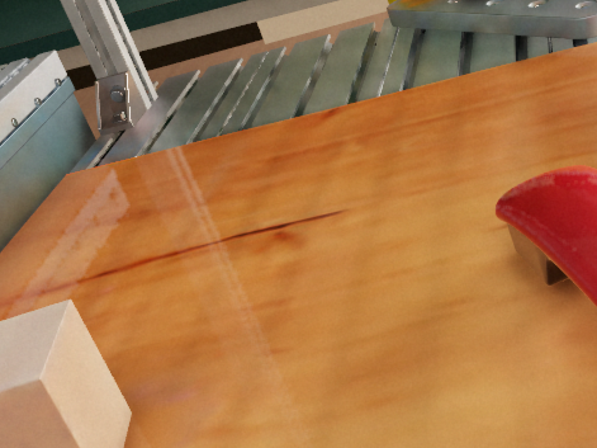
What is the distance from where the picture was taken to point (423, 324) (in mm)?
452

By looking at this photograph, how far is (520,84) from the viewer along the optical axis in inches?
25.84

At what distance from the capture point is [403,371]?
426 millimetres

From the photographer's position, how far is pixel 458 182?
563 mm

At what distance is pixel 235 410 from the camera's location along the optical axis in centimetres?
44.5

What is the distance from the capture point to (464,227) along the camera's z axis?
516mm

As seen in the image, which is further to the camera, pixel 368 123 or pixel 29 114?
pixel 29 114

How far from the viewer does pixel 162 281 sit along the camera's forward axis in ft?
1.909

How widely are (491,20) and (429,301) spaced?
0.351m

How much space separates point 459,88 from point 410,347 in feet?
0.947

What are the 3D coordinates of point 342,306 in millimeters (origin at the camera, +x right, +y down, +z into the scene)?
(21, 38, 490)

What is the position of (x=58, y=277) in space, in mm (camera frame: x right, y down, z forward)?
(-136, 31, 636)

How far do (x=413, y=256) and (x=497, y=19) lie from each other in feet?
0.998

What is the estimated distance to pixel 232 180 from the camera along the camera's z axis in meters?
0.678

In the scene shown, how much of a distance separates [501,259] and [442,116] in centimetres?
19.5
